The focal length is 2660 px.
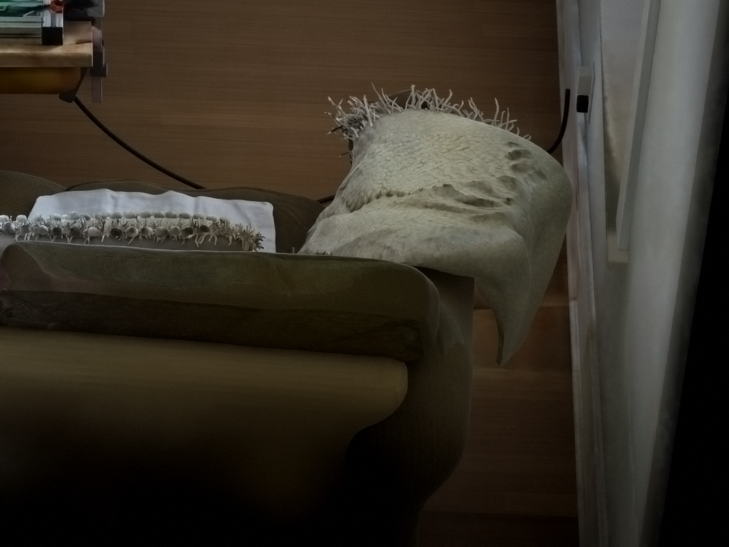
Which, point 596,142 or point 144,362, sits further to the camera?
point 596,142

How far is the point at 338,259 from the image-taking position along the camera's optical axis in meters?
4.180

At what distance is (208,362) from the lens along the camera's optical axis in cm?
416.6

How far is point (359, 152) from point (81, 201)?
545mm

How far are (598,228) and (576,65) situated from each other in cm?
78.7

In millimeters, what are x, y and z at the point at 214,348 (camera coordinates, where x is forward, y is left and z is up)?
(4191, 236, -119)

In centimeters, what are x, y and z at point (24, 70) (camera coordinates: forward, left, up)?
(498.6, 63.7, 38.0)

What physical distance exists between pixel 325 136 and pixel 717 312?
245.4 centimetres

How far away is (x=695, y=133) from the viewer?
3.868 m

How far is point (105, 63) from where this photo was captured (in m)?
5.092

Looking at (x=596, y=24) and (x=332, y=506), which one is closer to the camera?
(x=332, y=506)

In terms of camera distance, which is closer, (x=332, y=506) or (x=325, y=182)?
(x=332, y=506)

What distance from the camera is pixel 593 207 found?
5.559 m

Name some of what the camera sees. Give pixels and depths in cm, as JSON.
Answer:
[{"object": "cushion", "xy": [282, 297], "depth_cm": 414.1}, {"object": "cream blanket", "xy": [430, 159], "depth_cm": 468.8}]

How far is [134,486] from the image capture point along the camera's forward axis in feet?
14.043

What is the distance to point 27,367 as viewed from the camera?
4.160 metres

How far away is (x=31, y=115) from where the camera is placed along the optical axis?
611.3cm

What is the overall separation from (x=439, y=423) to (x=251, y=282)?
371mm
